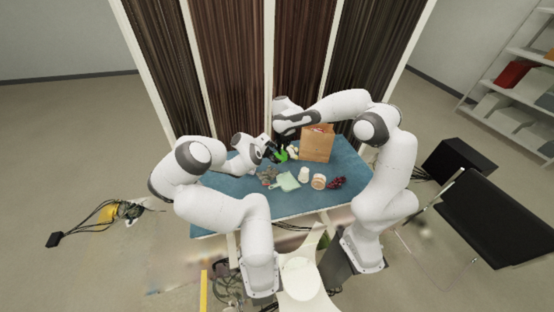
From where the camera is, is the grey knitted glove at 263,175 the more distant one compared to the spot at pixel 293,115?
Yes.

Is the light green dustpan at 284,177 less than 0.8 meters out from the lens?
No.

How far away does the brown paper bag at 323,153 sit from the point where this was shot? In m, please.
1.37

